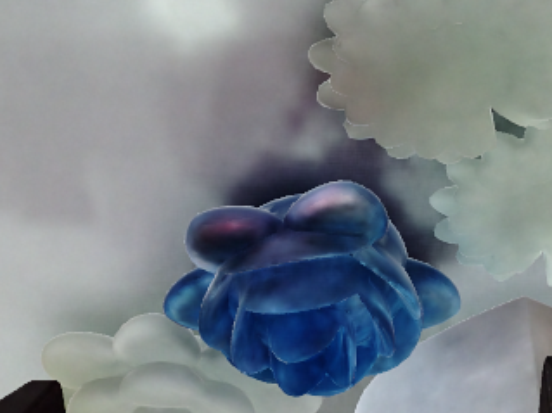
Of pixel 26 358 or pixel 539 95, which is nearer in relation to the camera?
pixel 539 95

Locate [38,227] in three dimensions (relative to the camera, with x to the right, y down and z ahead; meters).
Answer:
(-0.028, 0.002, 0.137)

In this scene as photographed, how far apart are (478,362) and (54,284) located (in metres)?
0.054

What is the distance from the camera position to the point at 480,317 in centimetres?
14.4

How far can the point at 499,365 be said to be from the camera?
13.7cm

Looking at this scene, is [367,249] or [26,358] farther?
[26,358]

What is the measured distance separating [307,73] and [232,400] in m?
0.050

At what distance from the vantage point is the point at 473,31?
0.107 m

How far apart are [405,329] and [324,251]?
18 mm

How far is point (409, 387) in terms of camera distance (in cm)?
14.7

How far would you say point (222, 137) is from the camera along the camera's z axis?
12.4 centimetres

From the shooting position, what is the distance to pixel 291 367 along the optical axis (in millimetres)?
127

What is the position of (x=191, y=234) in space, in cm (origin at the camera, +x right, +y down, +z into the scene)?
(-0.9, 0.3, 12.4)

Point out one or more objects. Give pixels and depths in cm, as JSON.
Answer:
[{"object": "blue wax succulent", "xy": [315, 311], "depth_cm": 12.4}]

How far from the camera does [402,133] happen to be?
11.5 centimetres

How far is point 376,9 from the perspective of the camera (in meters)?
0.104

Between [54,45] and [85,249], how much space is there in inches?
1.28
